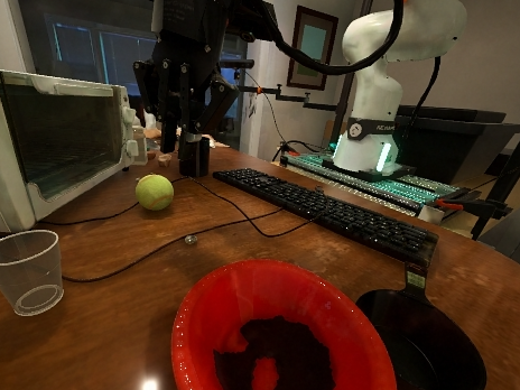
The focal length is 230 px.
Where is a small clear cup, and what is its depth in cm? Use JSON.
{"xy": [22, 271], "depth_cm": 18.3}
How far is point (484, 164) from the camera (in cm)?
85.2
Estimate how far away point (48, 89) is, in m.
0.295
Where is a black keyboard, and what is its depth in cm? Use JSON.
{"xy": [342, 223], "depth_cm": 38.1}
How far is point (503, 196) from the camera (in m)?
0.581
